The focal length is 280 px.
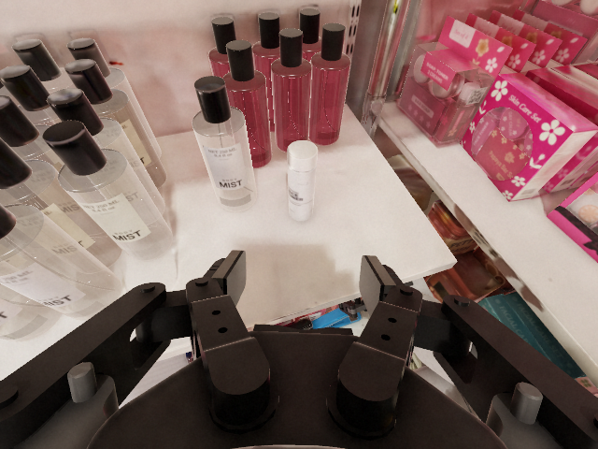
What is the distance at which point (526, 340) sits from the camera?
17.29 inches

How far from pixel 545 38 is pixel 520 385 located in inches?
21.16

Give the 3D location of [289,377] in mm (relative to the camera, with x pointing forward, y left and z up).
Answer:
(67, 2, -37)

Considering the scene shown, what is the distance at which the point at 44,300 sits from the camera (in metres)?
0.232

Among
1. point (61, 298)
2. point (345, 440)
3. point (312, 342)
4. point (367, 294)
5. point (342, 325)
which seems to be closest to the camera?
point (345, 440)

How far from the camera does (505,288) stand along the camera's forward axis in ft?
1.635

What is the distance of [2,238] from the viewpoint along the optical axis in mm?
190

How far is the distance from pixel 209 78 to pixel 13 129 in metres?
0.173

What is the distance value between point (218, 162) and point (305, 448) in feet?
0.968

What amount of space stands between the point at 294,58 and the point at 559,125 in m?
0.316

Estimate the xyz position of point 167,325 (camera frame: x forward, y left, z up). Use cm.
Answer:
(10.3, 4.9, -3.8)

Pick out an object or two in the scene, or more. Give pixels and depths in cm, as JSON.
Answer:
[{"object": "clear bottle", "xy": [232, 162], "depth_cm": 29.8}, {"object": "pink box", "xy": [581, 79], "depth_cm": 37.5}]

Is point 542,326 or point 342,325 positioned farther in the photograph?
point 342,325

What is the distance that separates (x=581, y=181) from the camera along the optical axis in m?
0.397

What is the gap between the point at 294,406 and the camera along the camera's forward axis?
0.195ft

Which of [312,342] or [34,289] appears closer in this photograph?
[312,342]

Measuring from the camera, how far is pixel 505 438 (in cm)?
6.1

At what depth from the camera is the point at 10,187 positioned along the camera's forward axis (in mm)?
217
